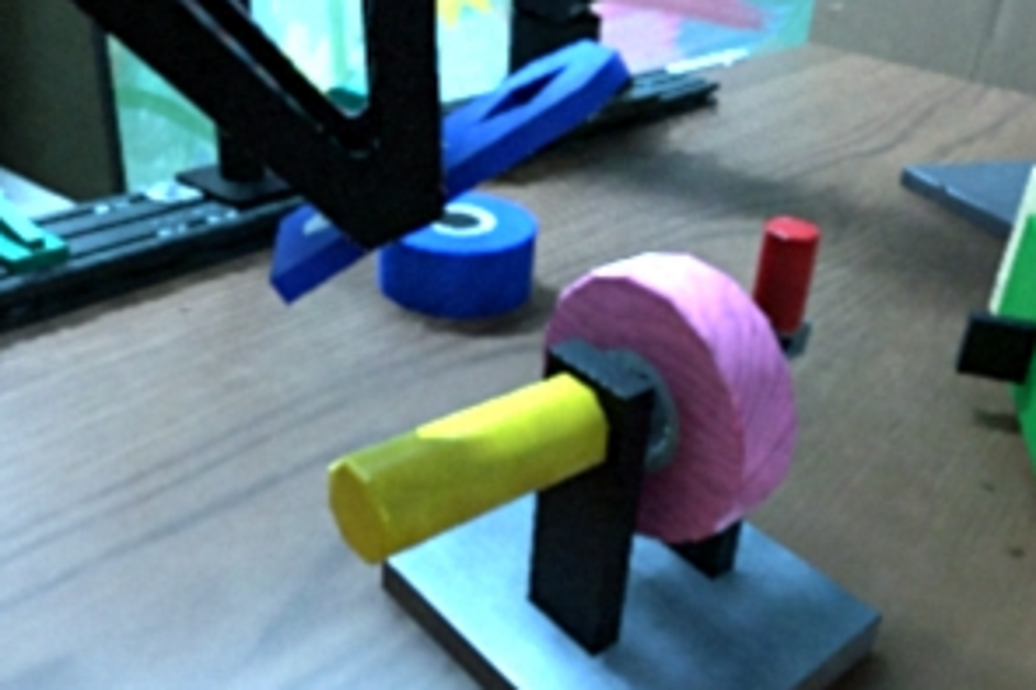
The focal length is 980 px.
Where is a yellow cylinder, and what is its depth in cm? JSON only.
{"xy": [393, 516], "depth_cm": 18.8}
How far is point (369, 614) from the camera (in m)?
0.282
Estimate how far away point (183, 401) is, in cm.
36.2
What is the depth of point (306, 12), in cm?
165.8
